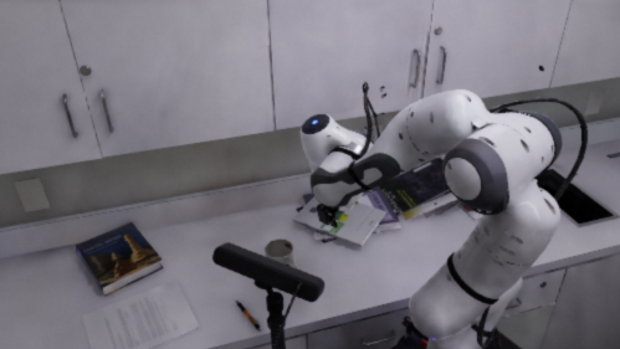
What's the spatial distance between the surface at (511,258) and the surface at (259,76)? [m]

About 0.77 m.

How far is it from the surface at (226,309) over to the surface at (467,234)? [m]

About 0.85 m.

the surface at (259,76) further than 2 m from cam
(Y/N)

N.

